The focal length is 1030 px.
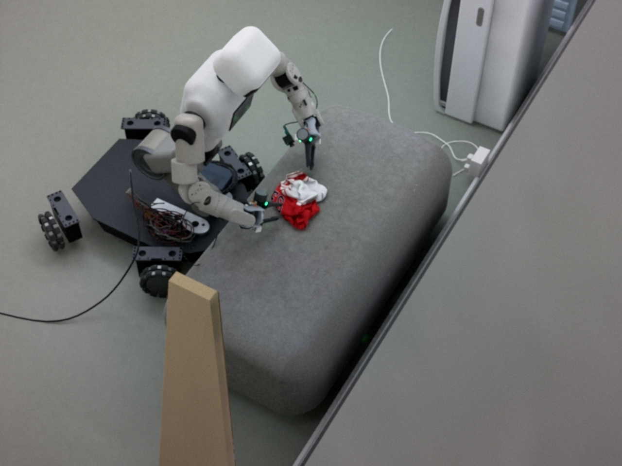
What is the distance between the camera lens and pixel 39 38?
4607mm

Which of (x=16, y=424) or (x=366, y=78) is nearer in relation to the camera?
(x=16, y=424)

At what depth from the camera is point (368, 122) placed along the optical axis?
3721 millimetres

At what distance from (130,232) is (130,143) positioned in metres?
0.447

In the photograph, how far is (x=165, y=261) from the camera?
3.643 meters

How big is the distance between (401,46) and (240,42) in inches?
67.67

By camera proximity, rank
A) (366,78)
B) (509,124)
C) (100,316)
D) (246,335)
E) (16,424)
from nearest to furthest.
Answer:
(246,335) → (16,424) → (100,316) → (509,124) → (366,78)

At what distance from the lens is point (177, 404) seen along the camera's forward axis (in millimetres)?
2521

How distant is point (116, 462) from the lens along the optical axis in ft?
10.870

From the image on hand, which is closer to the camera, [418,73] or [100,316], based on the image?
[100,316]

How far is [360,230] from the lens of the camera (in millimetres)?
3418

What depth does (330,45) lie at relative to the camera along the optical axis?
4.577 meters

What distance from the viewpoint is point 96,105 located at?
433.9 centimetres

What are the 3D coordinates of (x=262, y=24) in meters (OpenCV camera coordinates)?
(-0.219, -0.943, 4.668)

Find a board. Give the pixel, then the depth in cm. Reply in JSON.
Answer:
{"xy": [192, 347], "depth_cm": 225.6}

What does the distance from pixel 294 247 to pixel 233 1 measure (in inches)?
72.13

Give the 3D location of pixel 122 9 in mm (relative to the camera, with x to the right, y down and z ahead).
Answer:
(-863, -1023, 4732)

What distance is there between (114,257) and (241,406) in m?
0.798
